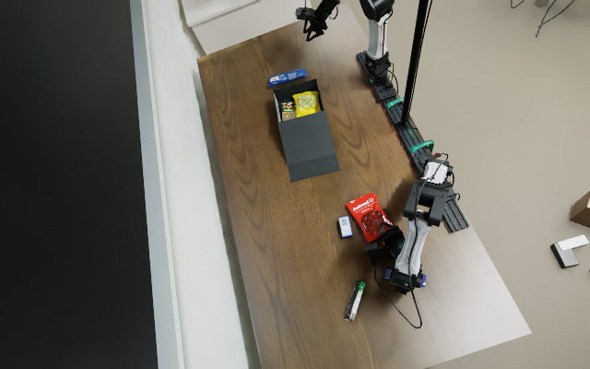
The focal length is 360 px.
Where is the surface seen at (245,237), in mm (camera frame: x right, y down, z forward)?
(-187, 201, 1370)

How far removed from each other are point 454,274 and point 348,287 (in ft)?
1.127

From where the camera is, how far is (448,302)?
1.133 m

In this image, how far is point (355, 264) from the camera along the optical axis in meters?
1.243

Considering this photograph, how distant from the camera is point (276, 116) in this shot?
1.599 metres

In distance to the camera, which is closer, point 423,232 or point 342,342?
point 423,232

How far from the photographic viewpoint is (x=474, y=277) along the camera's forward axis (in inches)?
45.26

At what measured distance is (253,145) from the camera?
1.555 metres

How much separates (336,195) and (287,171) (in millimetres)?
229

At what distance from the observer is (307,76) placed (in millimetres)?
1668

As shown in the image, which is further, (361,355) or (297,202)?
(297,202)

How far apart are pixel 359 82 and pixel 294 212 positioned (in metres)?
0.661

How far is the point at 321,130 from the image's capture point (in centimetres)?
145.8

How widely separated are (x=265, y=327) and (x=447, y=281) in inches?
24.13

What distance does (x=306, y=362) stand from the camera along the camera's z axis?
44.83 inches

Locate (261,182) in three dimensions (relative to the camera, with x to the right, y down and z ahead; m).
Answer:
(-0.137, -0.009, 1.465)

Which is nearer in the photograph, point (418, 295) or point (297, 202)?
point (418, 295)
